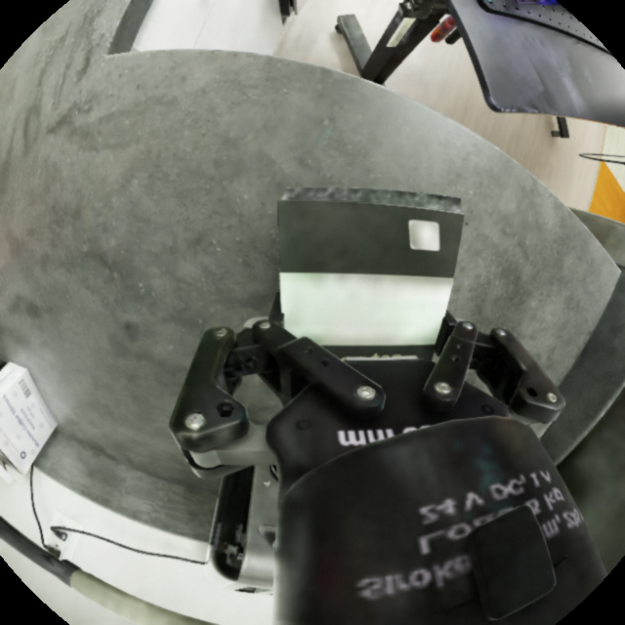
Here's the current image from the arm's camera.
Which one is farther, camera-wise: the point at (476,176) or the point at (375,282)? point at (476,176)
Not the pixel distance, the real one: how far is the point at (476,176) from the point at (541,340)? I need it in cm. 23.5
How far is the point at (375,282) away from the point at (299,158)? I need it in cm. 12.2
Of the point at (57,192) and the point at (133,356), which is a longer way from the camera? point at (133,356)
